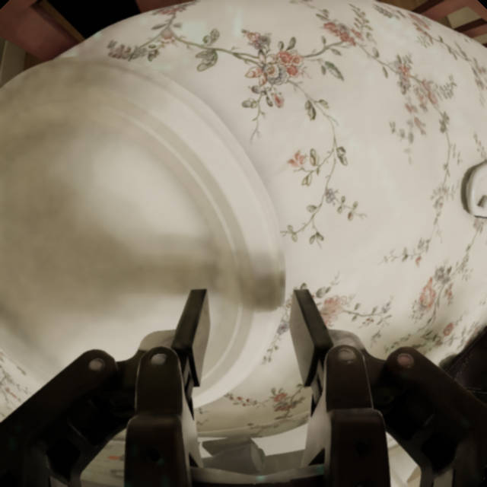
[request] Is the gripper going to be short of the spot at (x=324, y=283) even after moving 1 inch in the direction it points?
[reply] Yes
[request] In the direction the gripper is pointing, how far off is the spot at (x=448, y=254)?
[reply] Roughly 6.1 centimeters
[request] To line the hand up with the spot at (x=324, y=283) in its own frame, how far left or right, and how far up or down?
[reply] Right by 5.2 centimeters and down by 1.3 centimeters
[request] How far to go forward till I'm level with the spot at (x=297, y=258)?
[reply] Roughly 3.9 centimeters
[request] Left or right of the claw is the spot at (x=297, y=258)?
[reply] Right
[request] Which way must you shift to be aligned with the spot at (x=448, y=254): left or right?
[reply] Right
